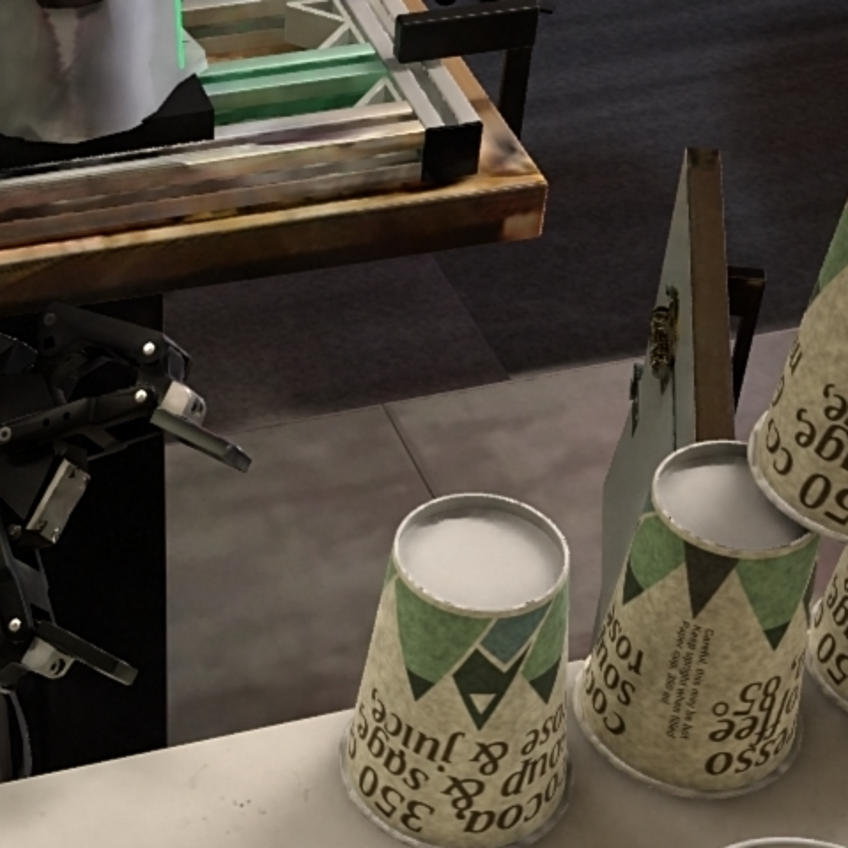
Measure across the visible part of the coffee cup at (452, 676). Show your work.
Real size ≈ 7.4 cm
Opposite edges: (362, 676), (566, 676)
Size in pixels = 566 − 362 = 204 px
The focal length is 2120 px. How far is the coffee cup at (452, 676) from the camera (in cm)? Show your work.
Depth = focal length × real size / size in pixels = 2120 × 7.4 / 204 = 76.9 cm
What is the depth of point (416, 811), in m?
0.781
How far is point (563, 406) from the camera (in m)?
2.336
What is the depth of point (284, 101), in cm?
138.0
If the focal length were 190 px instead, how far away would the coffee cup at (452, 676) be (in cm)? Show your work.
Depth = focal length × real size / size in pixels = 190 × 7.4 / 204 = 6.9 cm
